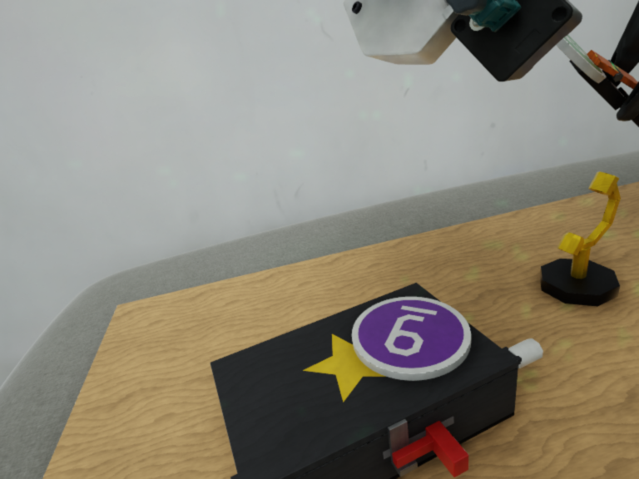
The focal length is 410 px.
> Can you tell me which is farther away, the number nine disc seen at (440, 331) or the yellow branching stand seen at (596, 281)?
yellow branching stand
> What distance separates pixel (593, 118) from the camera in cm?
71.9
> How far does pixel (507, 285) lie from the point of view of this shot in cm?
31.0
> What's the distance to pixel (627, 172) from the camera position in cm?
49.8
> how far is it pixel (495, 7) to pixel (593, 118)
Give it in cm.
74.8
